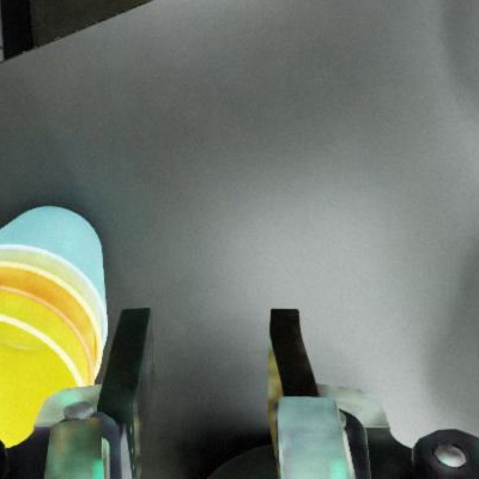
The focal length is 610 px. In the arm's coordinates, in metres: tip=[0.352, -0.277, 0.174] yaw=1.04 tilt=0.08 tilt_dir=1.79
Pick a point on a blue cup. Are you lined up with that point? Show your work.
Blue cup: at (46, 225)
Going straight down, the gripper lands at: (193, 153)
Gap right in the picture: about -0.072 m
Gap up in the picture: about -0.023 m
Picture right, in the arm's axes = (cos(yaw), sin(yaw)) = (cos(1.04), sin(1.04)) = (0.506, 0.862)
Picture up, in the arm's axes = (-sin(yaw), cos(yaw)) = (-0.862, 0.506)
Move = gap right * picture right + gap up * picture up = -0.072 * (0.506, 0.862) + (-0.023) * (-0.862, 0.506) = (-0.017, -0.074) m
New position = tip + move = (0.352, -0.277) + (-0.017, -0.074) = (0.335, -0.351) m
Length of the move = sqrt((-0.017)^2 + (-0.074)^2) = 0.076 m
Lined up (within 0.02 m)? 0.076 >= 0.02, so no
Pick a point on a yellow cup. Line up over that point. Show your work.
Yellow cup: at (56, 267)
Going straight down, the gripper lands at: (193, 153)
Gap right in the picture: about -0.059 m
Gap up in the picture: about -0.025 m
Picture right, in the arm's axes = (cos(yaw), sin(yaw)) = (cos(1.04), sin(1.04)) = (0.506, 0.862)
Picture up, in the arm's axes = (-sin(yaw), cos(yaw)) = (-0.862, 0.506)
Move = gap right * picture right + gap up * picture up = -0.059 * (0.506, 0.862) + (-0.025) * (-0.862, 0.506) = (-0.008, -0.064) m
New position = tip + move = (0.352, -0.277) + (-0.008, -0.064) = (0.344, -0.341) m
Length of the move = sqrt((-0.008)^2 + (-0.064)^2) = 0.064 m
Lined up before moving (within 0.02 m)? 0.064 >= 0.02, so no
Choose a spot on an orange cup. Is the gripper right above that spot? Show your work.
Orange cup: at (6, 283)
Going straight down, the gripper lands at: (193, 153)
Gap right in the picture: about -0.072 m
Gap up in the picture: about -0.018 m
Picture right, in the arm's axes = (cos(yaw), sin(yaw)) = (cos(1.04), sin(1.04)) = (0.506, 0.862)
Picture up, in the arm's axes = (-sin(yaw), cos(yaw)) = (-0.862, 0.506)
Move = gap right * picture right + gap up * picture up = -0.072 * (0.506, 0.862) + (-0.018) * (-0.862, 0.506) = (-0.021, -0.071) m
New position = tip + move = (0.352, -0.277) + (-0.021, -0.071) = (0.331, -0.348) m
Length of the move = sqrt((-0.021)^2 + (-0.071)^2) = 0.074 m
Lined up (within 0.02 m)? 0.074 >= 0.02, so no
